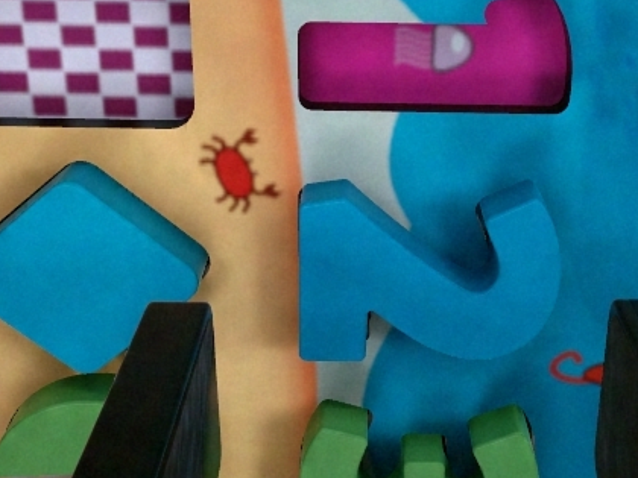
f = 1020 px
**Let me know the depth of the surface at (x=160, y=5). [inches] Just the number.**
5.8

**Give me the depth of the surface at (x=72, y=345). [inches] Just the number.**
6.0

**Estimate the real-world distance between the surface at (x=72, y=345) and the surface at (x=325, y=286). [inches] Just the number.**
1.5

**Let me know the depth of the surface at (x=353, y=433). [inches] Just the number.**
6.2

